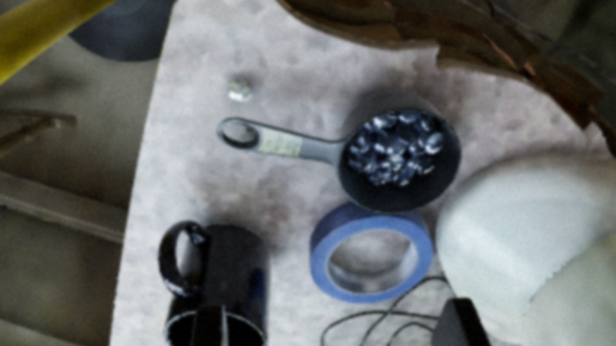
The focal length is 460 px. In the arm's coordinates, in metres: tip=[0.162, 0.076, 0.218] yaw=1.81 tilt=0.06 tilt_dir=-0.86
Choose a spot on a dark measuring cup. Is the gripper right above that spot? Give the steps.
Dark measuring cup: pixel (431, 190)
Where the gripper would land: (308, 48)
Error right in the picture ≈ 0.096 m
Error up in the picture ≈ -0.092 m
Picture right, in the arm's axes = (cos(yaw), sin(yaw)) = (cos(1.81), sin(1.81)) = (-0.237, 0.972)
Picture up, in the arm's axes = (-sin(yaw), cos(yaw)) = (-0.972, -0.237)
Move = error right × picture right + error up × picture up = 0.096 × (-0.237, 0.972) + (-0.092) × (-0.972, -0.237) = (0.067, 0.115) m
Goal = tip + move = (0.162, 0.076) + (0.067, 0.115) = (0.229, 0.191) m
Length of the move = √(0.067² + 0.115²) = 0.133 m
Lined up (within 0.02 m)? 0.133 ≥ 0.02, so no
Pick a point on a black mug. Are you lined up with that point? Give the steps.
Black mug: pixel (229, 266)
Where the gripper would land: (308, 48)
Error right in the picture ≈ -0.052 m
Error up in the picture ≈ -0.154 m
Picture right, in the arm's axes = (cos(yaw), sin(yaw)) = (cos(1.81), sin(1.81)) = (-0.237, 0.972)
Picture up, in the arm's axes = (-sin(yaw), cos(yaw)) = (-0.972, -0.237)
Move = error right × picture right + error up × picture up = -0.052 × (-0.237, 0.972) + (-0.154) × (-0.972, -0.237) = (0.162, -0.014) m
Goal = tip + move = (0.162, 0.076) + (0.162, -0.014) = (0.324, 0.062) m
Length of the move = √(0.162² + (-0.014)²) = 0.163 m
Lined up (within 0.02 m)? 0.163 ≥ 0.02, so no
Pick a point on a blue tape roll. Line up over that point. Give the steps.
Blue tape roll: pixel (332, 233)
Where the gripper would land: (308, 48)
Error right in the picture ≈ 0.027 m
Error up in the picture ≈ -0.140 m
Picture right, in the arm's axes = (cos(yaw), sin(yaw)) = (cos(1.81), sin(1.81)) = (-0.237, 0.972)
Picture up, in the arm's axes = (-sin(yaw), cos(yaw)) = (-0.972, -0.237)
Move = error right × picture right + error up × picture up = 0.027 × (-0.237, 0.972) + (-0.140) × (-0.972, -0.237) = (0.130, 0.059) m
Goal = tip + move = (0.162, 0.076) + (0.130, 0.059) = (0.292, 0.135) m
Length of the move = √(0.130² + 0.059²) = 0.143 m
Lined up already (within 0.02 m)? 0.143 ≥ 0.02, so no
